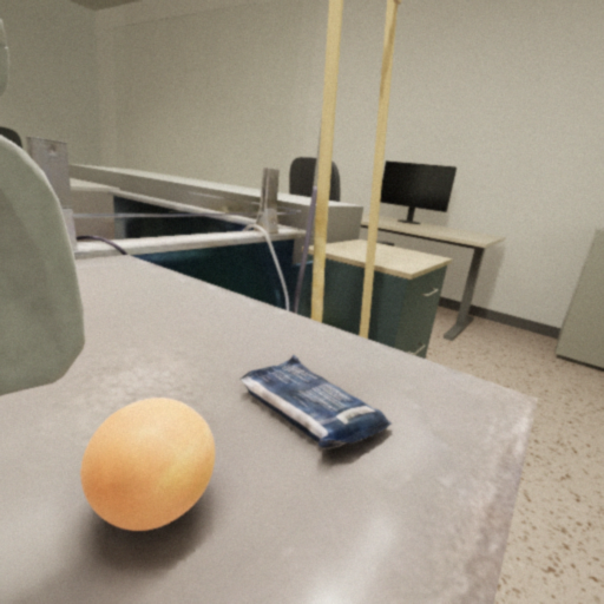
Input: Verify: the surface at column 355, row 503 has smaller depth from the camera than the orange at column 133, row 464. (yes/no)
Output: no
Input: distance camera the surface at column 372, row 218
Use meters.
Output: 1.123
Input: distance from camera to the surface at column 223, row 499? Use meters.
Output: 0.203
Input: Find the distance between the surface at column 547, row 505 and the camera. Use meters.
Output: 1.396
